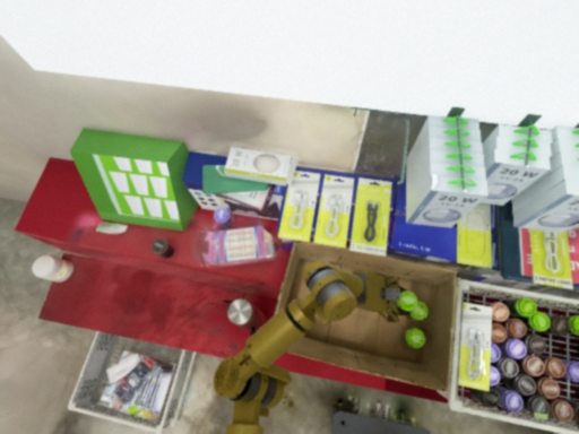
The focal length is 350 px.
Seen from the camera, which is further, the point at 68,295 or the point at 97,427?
the point at 97,427

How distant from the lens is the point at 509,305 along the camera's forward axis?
3.259 feet

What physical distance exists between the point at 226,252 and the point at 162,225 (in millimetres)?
250

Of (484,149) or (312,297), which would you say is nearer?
(312,297)

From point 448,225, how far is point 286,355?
799 millimetres

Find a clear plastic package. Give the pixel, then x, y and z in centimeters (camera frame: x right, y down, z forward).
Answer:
(257, 246), at (-10.2, 9.5, 110.5)

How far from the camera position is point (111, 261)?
4.675 ft

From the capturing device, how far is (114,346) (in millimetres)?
1794

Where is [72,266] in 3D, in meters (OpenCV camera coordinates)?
(-0.892, 0.203, 1.433)

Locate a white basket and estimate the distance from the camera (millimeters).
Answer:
[124, 402], 1644 millimeters

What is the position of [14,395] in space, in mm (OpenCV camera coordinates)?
(-1374, 889, 1735)

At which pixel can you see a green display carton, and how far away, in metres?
[121,170], 1.016 metres

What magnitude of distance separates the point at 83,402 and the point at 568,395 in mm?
1923

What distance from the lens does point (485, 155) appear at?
0.699m

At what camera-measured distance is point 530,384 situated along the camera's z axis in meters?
0.896

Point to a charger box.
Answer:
(537,136)

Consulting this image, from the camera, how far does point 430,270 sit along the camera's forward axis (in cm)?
93.7

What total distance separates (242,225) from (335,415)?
3.503 feet

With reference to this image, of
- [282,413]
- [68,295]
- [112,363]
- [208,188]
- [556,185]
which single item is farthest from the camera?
[112,363]

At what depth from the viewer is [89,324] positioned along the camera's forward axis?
1343mm

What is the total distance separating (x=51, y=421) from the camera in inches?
66.35
